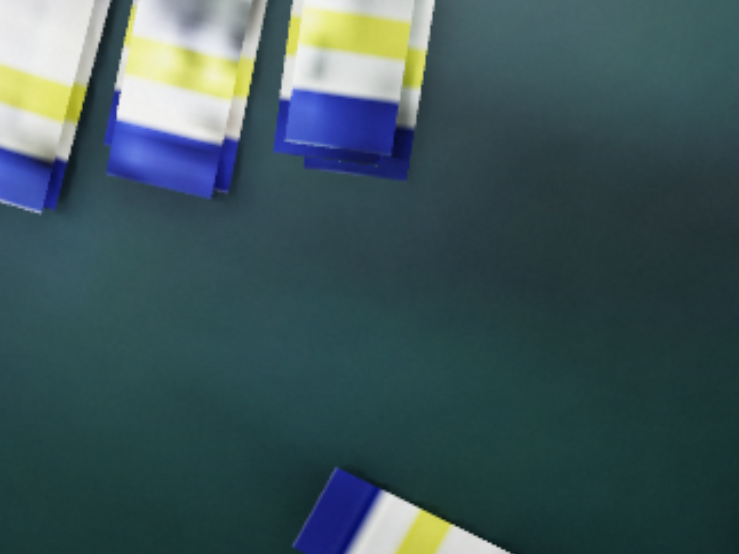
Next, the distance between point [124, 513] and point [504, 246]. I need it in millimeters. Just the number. 64
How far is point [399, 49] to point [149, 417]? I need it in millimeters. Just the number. 60
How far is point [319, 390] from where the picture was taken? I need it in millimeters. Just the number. 186
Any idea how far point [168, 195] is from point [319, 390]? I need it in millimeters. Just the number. 32
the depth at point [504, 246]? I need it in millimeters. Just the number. 178
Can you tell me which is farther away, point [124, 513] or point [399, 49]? point [124, 513]
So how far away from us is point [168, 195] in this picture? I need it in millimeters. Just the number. 181
